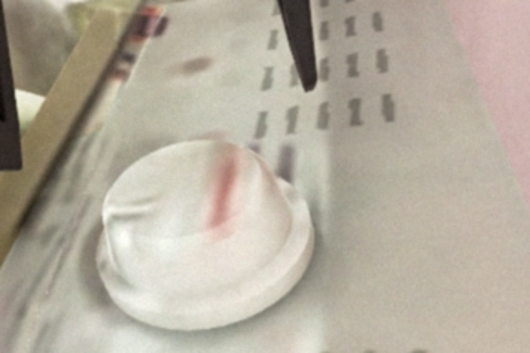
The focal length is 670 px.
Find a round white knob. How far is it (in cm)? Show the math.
Location: (157, 243)
Opposite edges: (99, 235), (313, 235)
Size in pixels = 313 - 99 = 214 px
Real size ~ 6.6 cm
Depth = focal length * real size / size in pixels = 670 * 6.6 / 214 = 20.7 cm
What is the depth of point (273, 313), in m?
0.194
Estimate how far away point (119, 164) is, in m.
0.279
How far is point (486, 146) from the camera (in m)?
0.227
